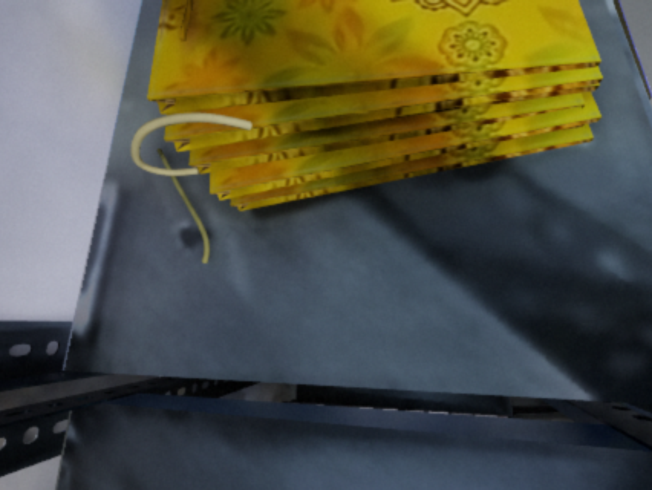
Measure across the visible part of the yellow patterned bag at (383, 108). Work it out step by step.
Real size ≈ 20.1 cm
Edges: (165, 133), (583, 87)
Size in the image = √((583 - 165)² + (133 - 87)²) = 421 px
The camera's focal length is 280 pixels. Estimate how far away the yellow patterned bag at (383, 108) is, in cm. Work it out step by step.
Depth = focal length × real size / size in the image = 280 × 20.1 / 421 = 13.4 cm
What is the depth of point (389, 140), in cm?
15.1
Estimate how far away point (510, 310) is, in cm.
13.3
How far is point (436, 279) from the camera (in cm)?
14.6
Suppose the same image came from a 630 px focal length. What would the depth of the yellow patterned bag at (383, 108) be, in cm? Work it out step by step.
Depth = focal length × real size / size in the image = 630 × 20.1 / 421 = 30.1 cm
